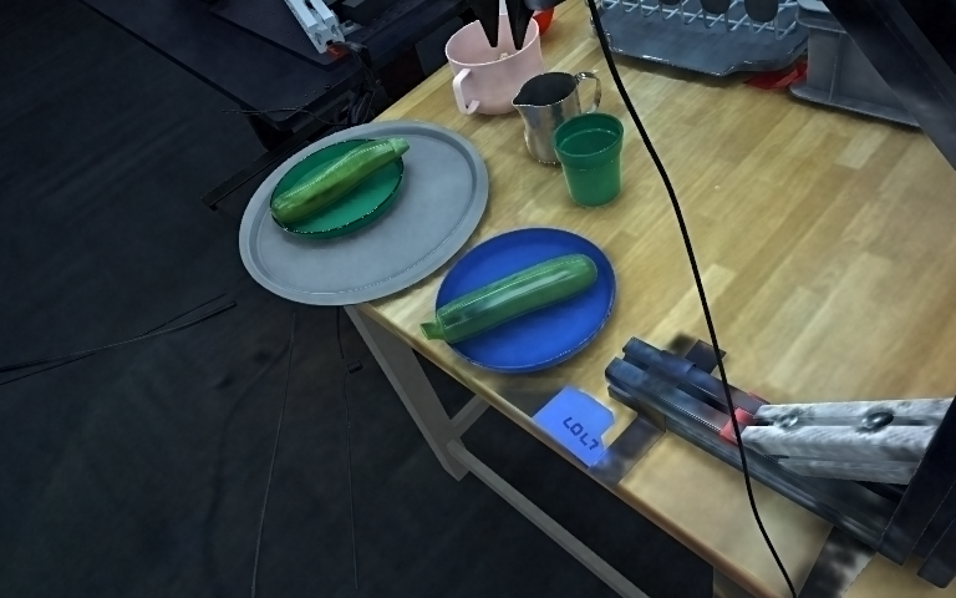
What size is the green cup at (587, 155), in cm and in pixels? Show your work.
Physical size ≈ 10.1 cm
Opposite edges: (587, 113), (587, 206)
Size in pixels = 206 − 113 = 93 px
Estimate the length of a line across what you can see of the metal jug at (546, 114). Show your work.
Physical size ≈ 9.7 cm
Opposite edges: (527, 141), (577, 73)
Size in pixels = √((577 − 527)² + (141 − 73)²) = 84 px
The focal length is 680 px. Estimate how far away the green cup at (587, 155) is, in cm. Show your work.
Depth = focal length × physical size ÷ size in pixels = 680 × 10.1 ÷ 93 = 73.8 cm
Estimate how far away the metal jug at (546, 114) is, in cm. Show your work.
Depth = focal length × physical size ÷ size in pixels = 680 × 9.7 ÷ 84 = 78.5 cm
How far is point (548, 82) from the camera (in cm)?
82.4
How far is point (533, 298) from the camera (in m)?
0.65
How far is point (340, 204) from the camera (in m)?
0.88
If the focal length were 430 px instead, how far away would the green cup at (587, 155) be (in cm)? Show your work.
Depth = focal length × physical size ÷ size in pixels = 430 × 10.1 ÷ 93 = 46.7 cm
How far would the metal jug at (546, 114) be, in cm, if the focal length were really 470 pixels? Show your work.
Depth = focal length × physical size ÷ size in pixels = 470 × 9.7 ÷ 84 = 54.3 cm
